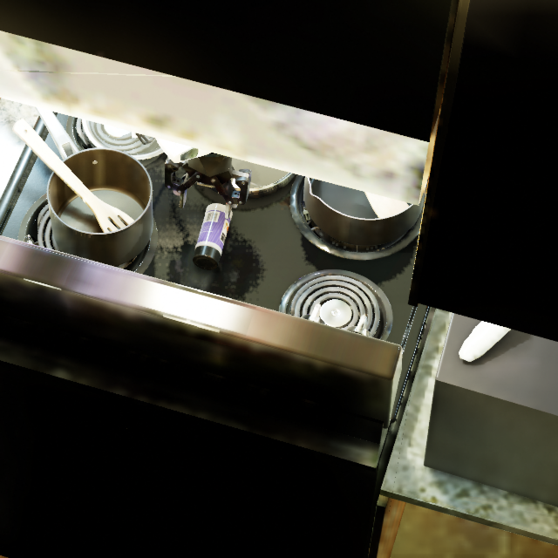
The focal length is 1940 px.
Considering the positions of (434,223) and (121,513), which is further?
(121,513)

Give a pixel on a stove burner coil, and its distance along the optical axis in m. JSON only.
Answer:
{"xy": [341, 319], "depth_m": 3.214}

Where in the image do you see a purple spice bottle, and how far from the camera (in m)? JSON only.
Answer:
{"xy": [216, 227], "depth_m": 3.264}

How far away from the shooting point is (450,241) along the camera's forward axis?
2.46 meters

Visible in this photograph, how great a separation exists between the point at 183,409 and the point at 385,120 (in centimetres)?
96.4

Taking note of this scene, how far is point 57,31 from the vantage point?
2335mm

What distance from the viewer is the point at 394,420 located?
3126 millimetres

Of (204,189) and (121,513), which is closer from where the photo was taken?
(204,189)

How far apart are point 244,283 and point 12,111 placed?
0.58 metres

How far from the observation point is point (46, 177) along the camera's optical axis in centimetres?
336.2

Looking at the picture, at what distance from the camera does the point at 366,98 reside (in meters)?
2.26

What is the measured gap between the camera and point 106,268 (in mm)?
2924

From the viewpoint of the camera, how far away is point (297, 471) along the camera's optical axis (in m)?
3.22

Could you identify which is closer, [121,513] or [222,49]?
[222,49]

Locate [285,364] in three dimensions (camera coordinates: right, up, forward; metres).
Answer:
(0.010, -0.127, 2.897)

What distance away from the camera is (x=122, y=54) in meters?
2.33

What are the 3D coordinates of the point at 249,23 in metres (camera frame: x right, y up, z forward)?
(-0.033, 0.292, 2.213)

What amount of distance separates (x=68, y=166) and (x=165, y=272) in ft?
0.79

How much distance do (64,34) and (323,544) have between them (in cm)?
137.6

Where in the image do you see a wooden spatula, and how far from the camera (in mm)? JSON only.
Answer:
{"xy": [46, 157], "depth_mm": 3205}
